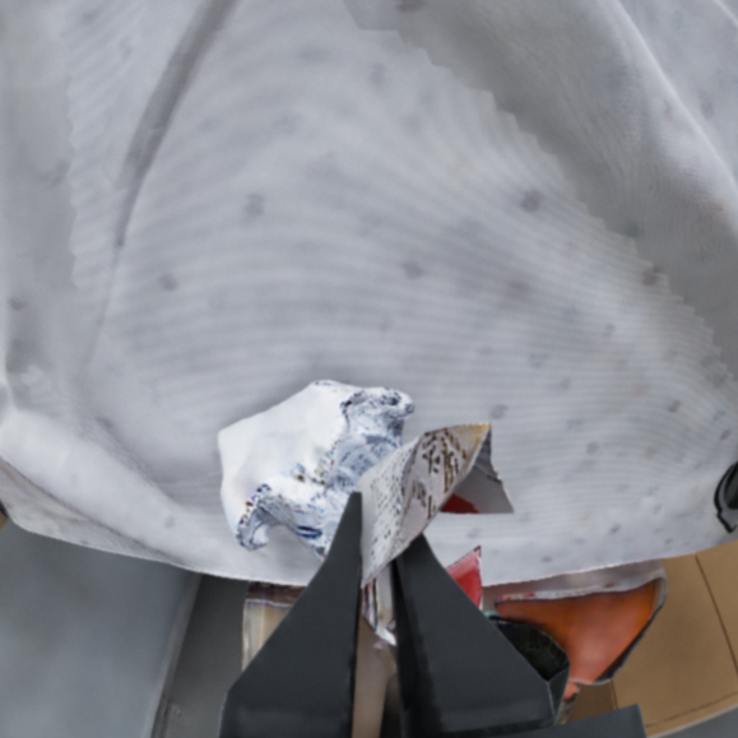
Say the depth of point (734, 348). 150 mm
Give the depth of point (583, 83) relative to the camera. 97 mm
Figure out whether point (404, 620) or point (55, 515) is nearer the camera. point (404, 620)
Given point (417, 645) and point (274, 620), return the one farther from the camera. point (274, 620)
